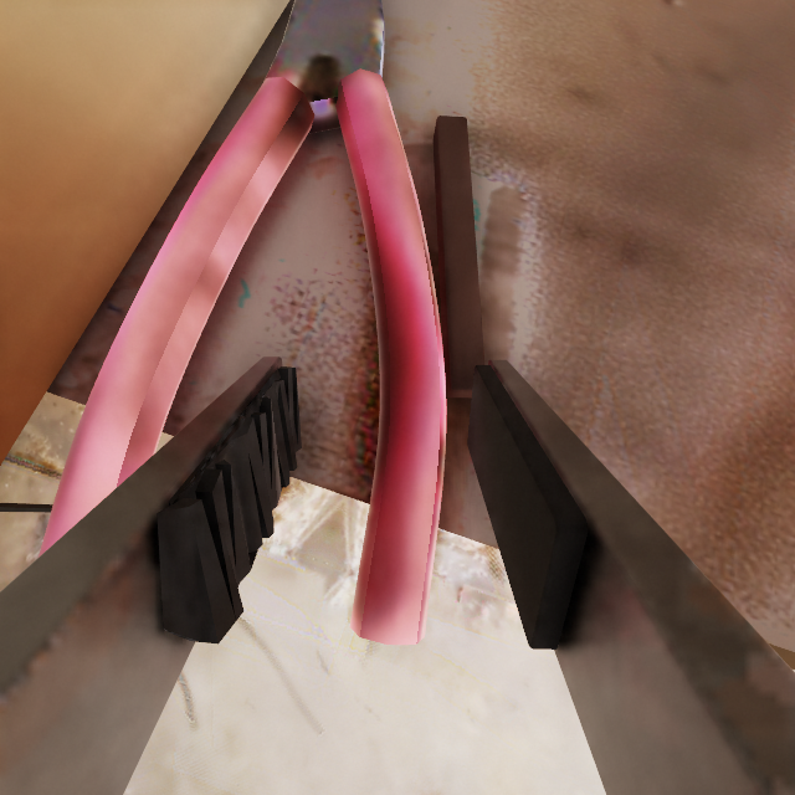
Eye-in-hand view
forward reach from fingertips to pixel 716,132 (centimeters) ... 8.1
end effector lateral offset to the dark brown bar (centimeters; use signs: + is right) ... 1.8
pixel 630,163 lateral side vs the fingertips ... right
